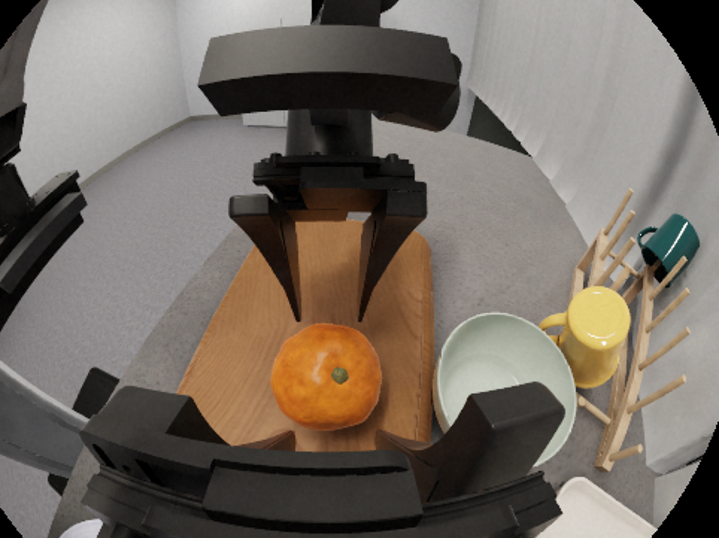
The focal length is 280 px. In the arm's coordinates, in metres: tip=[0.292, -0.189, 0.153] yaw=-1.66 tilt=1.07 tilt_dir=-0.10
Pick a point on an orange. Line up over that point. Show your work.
Orange: pixel (342, 368)
Where the gripper would land: (333, 448)
Error right in the image ≈ 0.003 m
Error up in the image ≈ 0.035 m
Image right, in the arm's axes = (cos(yaw), sin(yaw)) = (cos(-1.66), sin(-1.66)) = (-0.089, -0.996)
Image up, in the arm's axes = (-sin(yaw), cos(yaw)) = (0.996, -0.089)
Move = error right · image right + error up · image up = 0.003 · (-0.089, -0.996) + 0.035 · (0.996, -0.089) = (0.035, -0.006) m
Goal = tip + move = (0.292, -0.189) + (0.035, -0.006) = (0.327, -0.195) m
Distance to move = √(0.035² + (-0.006)²) = 0.036 m
Lined up to begin with (within 0.02 m)? 0.036 ≥ 0.02, so no
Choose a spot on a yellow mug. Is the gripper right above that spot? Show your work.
Yellow mug: pixel (584, 328)
Where the gripper would land: (333, 448)
Error right in the image ≈ 0.198 m
Error up in the image ≈ 0.048 m
Image right, in the arm's axes = (cos(yaw), sin(yaw)) = (cos(-1.66), sin(-1.66)) = (-0.089, -0.996)
Image up, in the arm's axes = (-sin(yaw), cos(yaw)) = (0.996, -0.089)
Move = error right · image right + error up · image up = 0.198 · (-0.089, -0.996) + 0.048 · (0.996, -0.089) = (0.030, -0.201) m
Goal = tip + move = (0.292, -0.189) + (0.030, -0.201) = (0.322, -0.390) m
Distance to move = √(0.030² + (-0.201)²) = 0.203 m
Lined up (within 0.02 m)? 0.203 ≥ 0.02, so no
